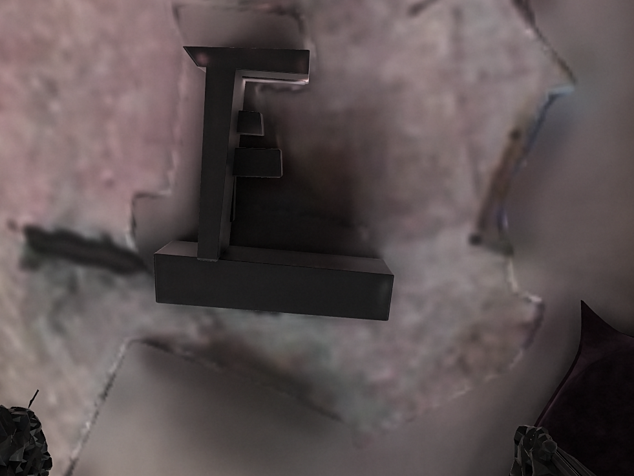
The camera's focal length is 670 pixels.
distance from camera to the black plastic clip located at 301,288?
Answer: About 5.0 inches
Let me check the distance from pixel 57,256 to the black plastic clip located at 301,288.
Answer: About 2.2 inches
Tell me the distance from the viewpoint to pixel 375,419.
Answer: About 5.9 inches
Is pixel 194,360 more distant from the camera than 11 inches? True or false?
Answer: False
How far does pixel 339,103 lie from the point of view of this shot?
Answer: About 5.5 inches
Which one's further back, pixel 223,184 or pixel 465,168?
Answer: Pixel 465,168
What is the depth value of pixel 57,256?
Answer: About 5.7 inches
What's the distance from my viewpoint to pixel 231,180?
Answer: About 5.3 inches
